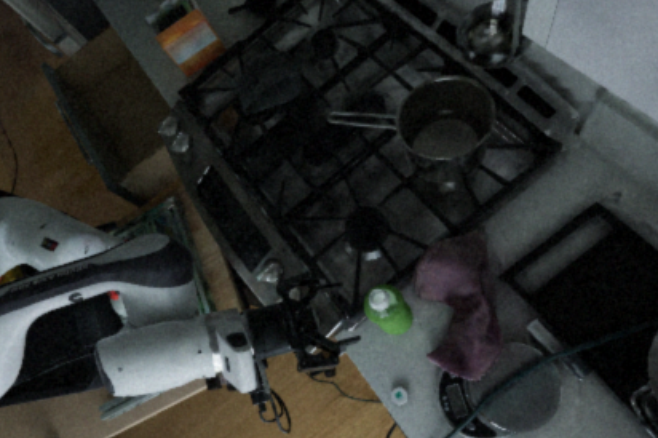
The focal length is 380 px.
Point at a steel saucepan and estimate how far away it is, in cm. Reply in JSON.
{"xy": [430, 123], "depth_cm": 78.5}
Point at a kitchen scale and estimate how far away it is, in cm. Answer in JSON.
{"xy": [508, 405], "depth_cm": 62.5}
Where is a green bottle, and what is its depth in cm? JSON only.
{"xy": [393, 318], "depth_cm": 59.0}
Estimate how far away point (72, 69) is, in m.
1.366
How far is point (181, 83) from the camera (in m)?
1.066
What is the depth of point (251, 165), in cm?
96.8
